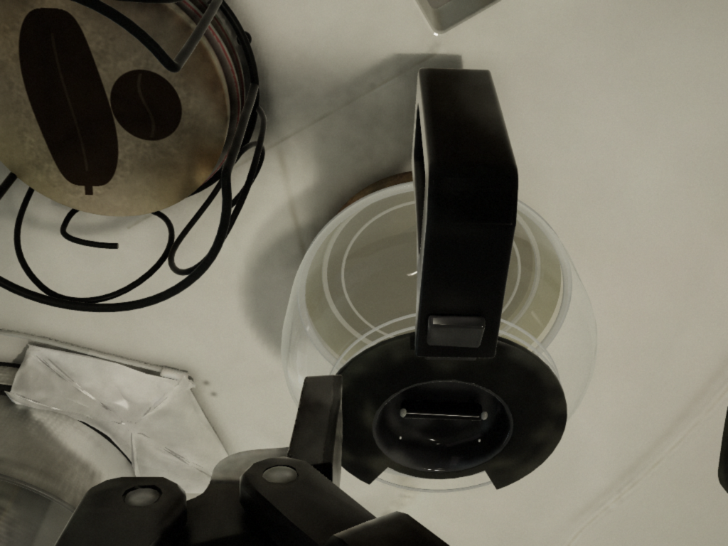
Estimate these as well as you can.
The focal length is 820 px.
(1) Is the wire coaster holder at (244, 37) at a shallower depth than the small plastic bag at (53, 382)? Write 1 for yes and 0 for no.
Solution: 1
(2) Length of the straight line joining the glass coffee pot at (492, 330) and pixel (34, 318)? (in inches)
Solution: approx. 10.0 in
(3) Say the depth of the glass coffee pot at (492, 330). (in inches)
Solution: approx. 10.5 in
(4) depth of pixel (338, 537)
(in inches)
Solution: approx. 3.8 in
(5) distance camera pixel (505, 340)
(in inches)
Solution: approx. 10.9 in
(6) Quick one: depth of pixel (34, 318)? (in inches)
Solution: approx. 16.2 in
